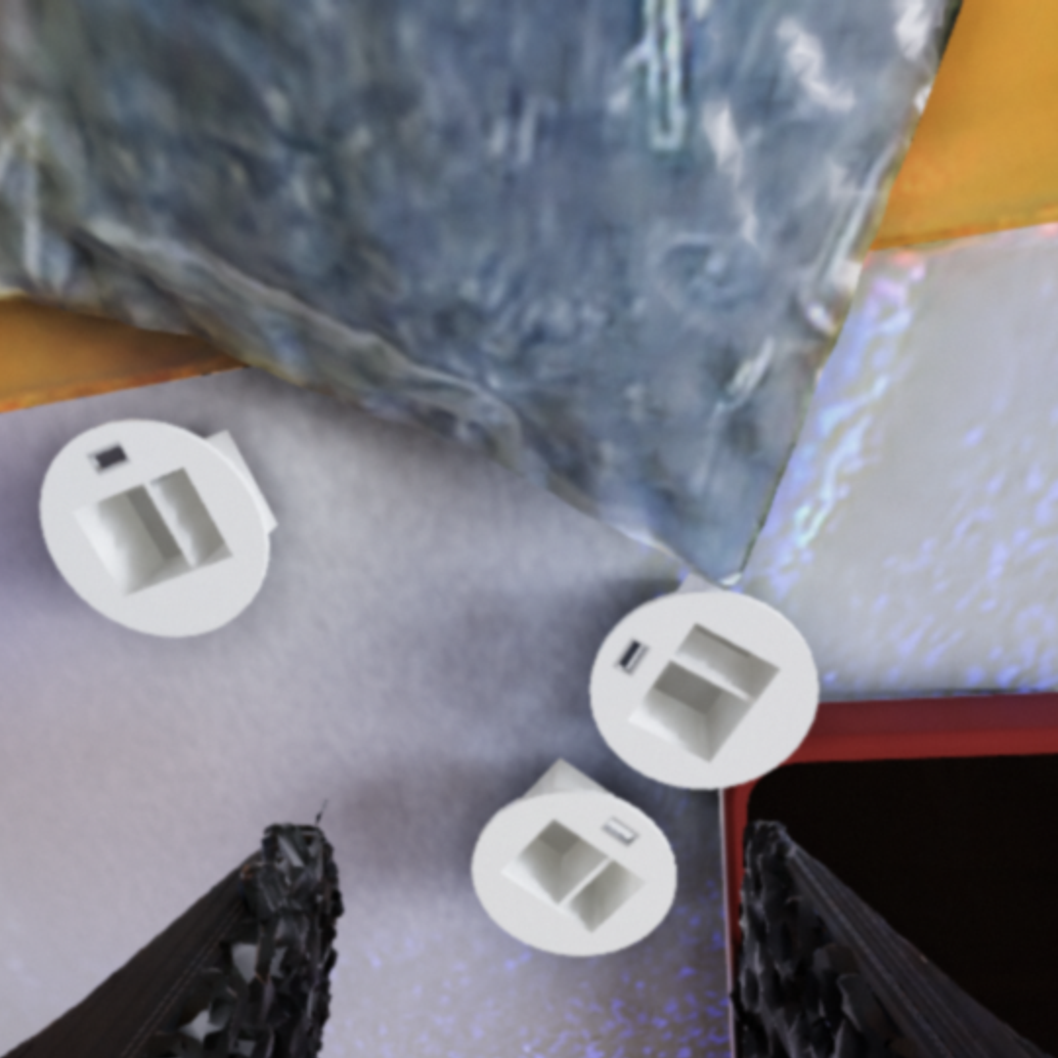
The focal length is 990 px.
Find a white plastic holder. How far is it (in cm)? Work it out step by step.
Pixel: (143, 540)
Edge pixels: (41, 512), (269, 543)
Size in pixels = √((269 − 41)² + (543 − 512)²) = 230 px
True size ≈ 3.3 cm
Distance from the camera = focal length × true size / size in pixels = 990 × 3.3 / 230 = 14.2 cm
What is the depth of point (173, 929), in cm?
7.3
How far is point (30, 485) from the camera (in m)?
0.156
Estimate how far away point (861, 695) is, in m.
0.158
